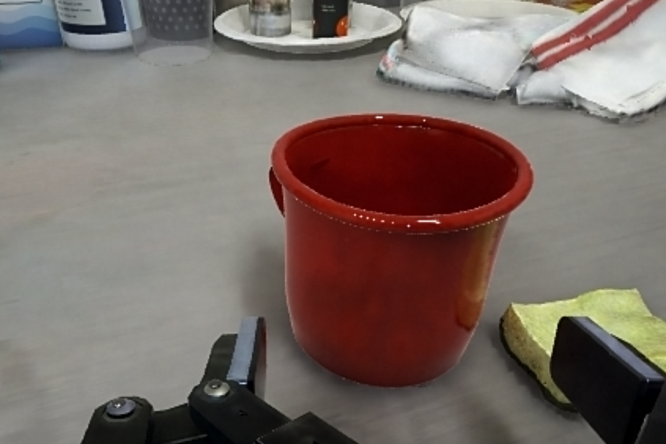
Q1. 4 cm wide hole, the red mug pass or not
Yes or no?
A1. no

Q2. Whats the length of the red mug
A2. It measures roughly 11.2 cm.

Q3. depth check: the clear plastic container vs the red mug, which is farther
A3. Looks like the clear plastic container.

